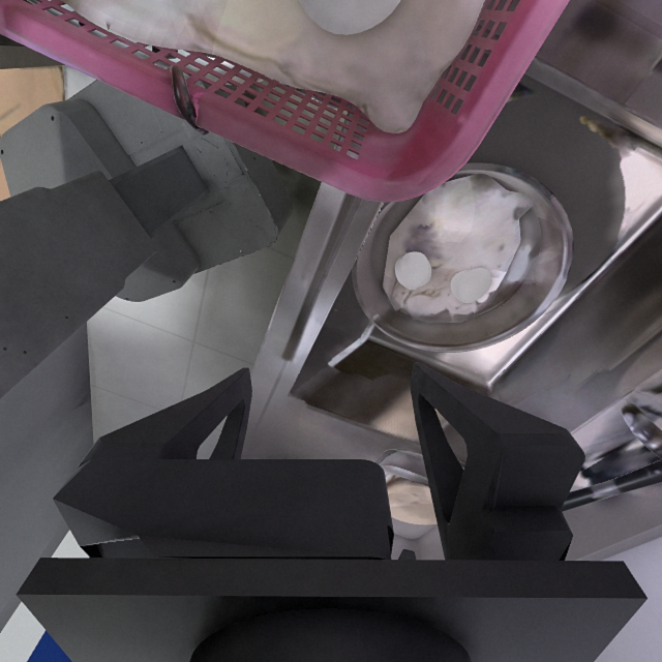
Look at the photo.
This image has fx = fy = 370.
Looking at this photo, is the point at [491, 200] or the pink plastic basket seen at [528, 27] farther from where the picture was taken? the point at [491, 200]
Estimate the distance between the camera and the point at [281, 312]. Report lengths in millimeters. about 493 mm
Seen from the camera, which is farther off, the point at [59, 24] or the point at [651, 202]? the point at [651, 202]
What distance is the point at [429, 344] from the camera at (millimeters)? about 694 mm
